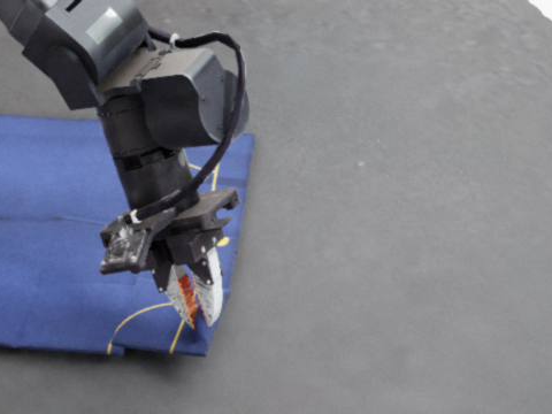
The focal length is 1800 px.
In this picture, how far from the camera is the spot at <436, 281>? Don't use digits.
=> One hundred fifty-seven centimetres.
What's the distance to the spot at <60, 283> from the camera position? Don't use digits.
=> One hundred fifty-four centimetres.
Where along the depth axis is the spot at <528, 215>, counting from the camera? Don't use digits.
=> One hundred sixty-three centimetres.
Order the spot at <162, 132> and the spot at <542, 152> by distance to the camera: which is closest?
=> The spot at <162, 132>.
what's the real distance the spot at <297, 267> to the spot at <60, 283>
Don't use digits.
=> Twenty-one centimetres.
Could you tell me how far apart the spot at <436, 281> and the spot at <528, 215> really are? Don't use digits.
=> Twelve centimetres.
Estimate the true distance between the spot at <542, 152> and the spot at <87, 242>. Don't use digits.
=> Forty-four centimetres.
